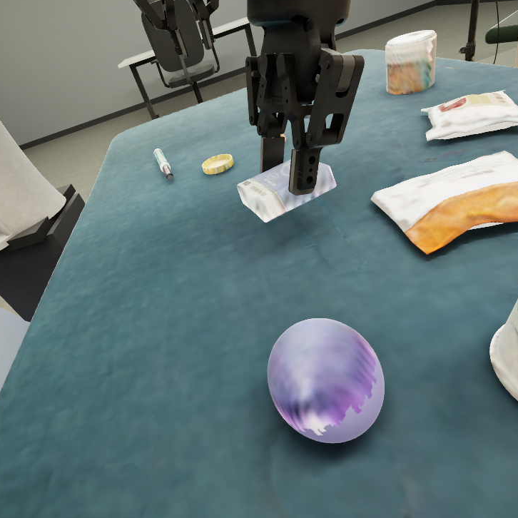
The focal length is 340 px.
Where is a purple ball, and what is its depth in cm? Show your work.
Location: (310, 384)
Opposite edges: (267, 380), (383, 380)
Span in the image = 383 - 267 = 116 px
Actual span ≈ 5.4 cm
Distance from the camera = focal length * actual span / span in the image = 340 * 5.4 / 116 = 15.8 cm
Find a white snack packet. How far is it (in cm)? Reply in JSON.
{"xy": [469, 110], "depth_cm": 38.0}
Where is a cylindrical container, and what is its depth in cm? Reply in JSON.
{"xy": [407, 61], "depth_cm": 51.5}
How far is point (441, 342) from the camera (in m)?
0.205
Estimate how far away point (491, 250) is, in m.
0.250
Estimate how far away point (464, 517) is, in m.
0.142
